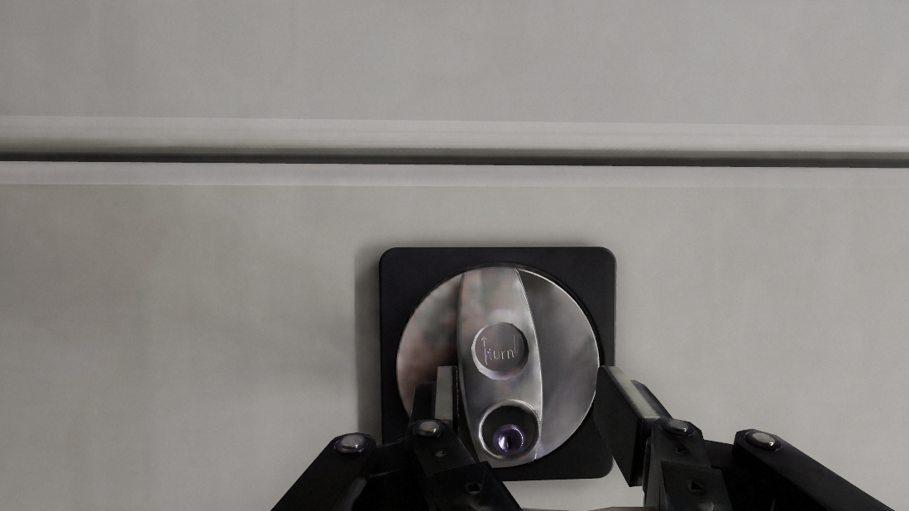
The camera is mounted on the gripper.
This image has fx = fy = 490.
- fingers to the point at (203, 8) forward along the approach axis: 1.5 inches
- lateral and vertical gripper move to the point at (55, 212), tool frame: 6.4 inches to the left, 2.3 inches up
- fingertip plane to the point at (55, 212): 0.8 inches
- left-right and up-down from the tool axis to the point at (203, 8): 4.3 inches to the left, 5.0 inches up
